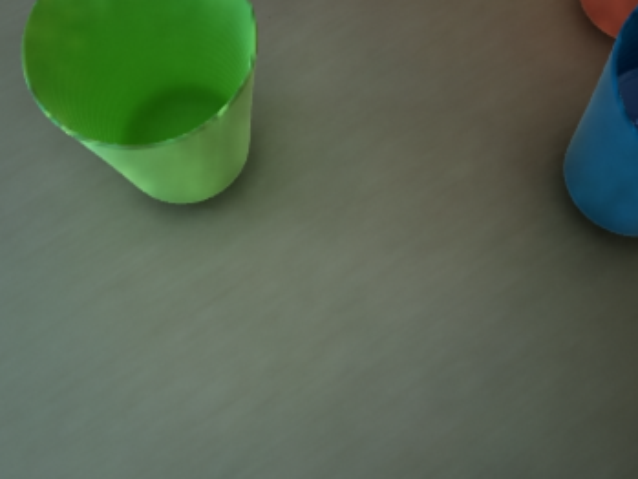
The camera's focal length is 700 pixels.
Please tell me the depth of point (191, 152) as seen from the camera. 236 millimetres
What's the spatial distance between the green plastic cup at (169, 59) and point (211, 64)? 18 millimetres
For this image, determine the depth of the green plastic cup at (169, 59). 295 millimetres
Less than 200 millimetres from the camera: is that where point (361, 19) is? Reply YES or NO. NO
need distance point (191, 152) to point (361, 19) 136 millimetres
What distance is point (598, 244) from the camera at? 299 millimetres
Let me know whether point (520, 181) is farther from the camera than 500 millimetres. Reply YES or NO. NO
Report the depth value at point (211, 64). 294 millimetres
